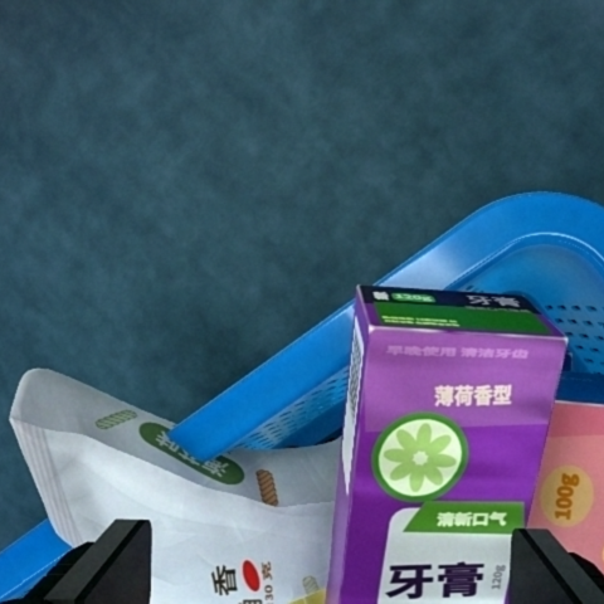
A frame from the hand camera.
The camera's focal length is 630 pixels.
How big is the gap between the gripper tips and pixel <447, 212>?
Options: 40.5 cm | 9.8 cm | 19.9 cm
19.9 cm
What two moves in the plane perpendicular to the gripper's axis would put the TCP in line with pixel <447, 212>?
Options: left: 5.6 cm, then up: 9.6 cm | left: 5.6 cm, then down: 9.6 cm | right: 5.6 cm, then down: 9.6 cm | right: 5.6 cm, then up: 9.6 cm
right: 5.6 cm, then up: 9.6 cm
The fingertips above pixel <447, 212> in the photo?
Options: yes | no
no
